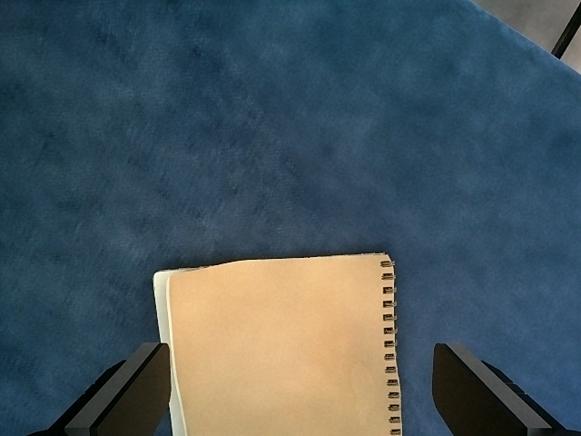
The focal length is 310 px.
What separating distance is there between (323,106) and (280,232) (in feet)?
0.267

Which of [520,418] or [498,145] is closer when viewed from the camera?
[520,418]

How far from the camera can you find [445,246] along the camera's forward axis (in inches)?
7.82

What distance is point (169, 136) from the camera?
7.53 inches

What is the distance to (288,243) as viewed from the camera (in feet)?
0.650

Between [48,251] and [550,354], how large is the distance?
1.094 ft

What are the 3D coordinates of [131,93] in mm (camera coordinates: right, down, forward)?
(-96, -75, 189)

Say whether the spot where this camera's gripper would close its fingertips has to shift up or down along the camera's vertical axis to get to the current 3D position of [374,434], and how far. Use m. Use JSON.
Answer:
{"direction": "down", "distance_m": 0.090}

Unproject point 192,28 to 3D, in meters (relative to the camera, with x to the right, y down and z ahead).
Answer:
(-0.058, -0.112, 0.185)

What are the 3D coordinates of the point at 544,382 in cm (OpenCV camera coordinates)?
(16.9, 11.0, 20.8)

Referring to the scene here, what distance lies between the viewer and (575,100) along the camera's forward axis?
0.189 metres

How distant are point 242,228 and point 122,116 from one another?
10.0 centimetres

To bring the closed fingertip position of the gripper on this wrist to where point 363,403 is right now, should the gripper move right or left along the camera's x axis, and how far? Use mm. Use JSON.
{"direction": "right", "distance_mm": 42}

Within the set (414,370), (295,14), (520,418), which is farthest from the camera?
(414,370)

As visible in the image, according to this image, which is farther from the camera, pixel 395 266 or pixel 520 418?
pixel 395 266

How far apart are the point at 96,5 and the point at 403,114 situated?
0.193m

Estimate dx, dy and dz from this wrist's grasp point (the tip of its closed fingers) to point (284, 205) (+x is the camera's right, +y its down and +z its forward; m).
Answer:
(-0.007, -0.056, 0.089)

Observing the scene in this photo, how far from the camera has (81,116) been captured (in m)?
0.190

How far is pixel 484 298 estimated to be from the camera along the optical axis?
20.2cm

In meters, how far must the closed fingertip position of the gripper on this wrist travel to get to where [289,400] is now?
0.110

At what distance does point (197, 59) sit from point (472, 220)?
196 mm

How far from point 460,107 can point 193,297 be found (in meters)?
0.197

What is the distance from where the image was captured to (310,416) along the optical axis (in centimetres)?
19.7

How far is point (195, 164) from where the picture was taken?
193 mm

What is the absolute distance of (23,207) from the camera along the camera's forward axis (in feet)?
0.642

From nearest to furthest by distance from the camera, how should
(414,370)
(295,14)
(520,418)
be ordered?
1. (520,418)
2. (295,14)
3. (414,370)
